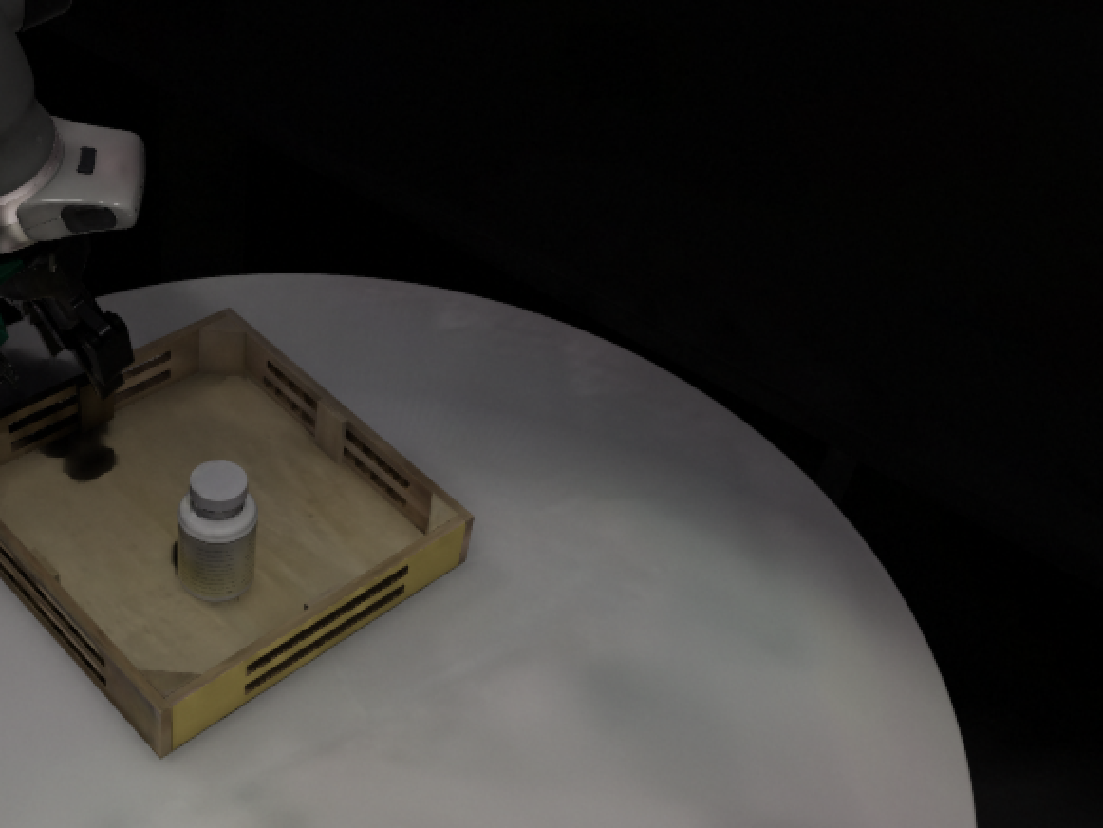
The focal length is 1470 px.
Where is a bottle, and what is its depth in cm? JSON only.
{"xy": [221, 551], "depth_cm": 102.3}
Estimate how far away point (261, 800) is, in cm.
95.2
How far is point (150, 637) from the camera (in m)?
1.032
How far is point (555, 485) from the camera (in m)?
1.200
